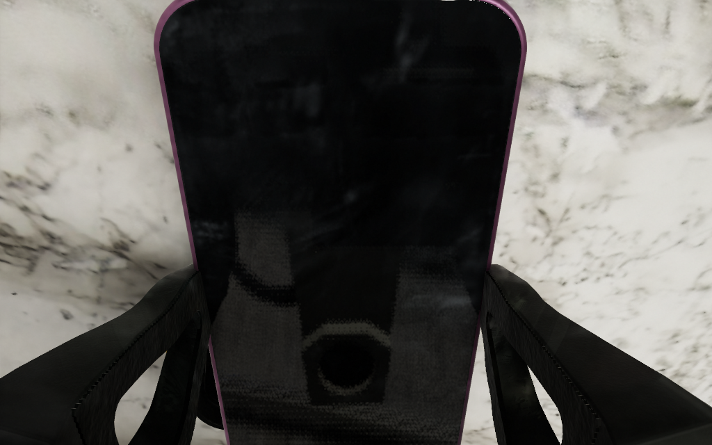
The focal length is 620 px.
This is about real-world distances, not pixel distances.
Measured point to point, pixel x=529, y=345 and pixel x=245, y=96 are seventy-three millimetres apart.
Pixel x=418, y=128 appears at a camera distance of one hundred twenty-seven millimetres.
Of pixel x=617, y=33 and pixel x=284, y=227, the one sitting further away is pixel x=617, y=33.
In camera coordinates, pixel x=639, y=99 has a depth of one hundred seventy-seven millimetres.
